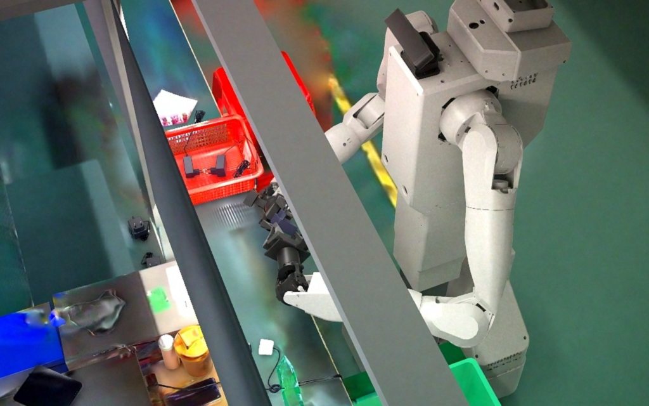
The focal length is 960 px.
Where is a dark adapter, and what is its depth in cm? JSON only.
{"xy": [286, 226], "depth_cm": 253.1}
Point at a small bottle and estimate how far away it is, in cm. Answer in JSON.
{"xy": [172, 356], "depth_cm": 252.9}
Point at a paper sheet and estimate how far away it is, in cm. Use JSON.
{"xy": [167, 112], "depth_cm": 328.0}
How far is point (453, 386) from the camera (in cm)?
141.1
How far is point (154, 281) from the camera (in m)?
2.622
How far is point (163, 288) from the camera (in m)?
2.608
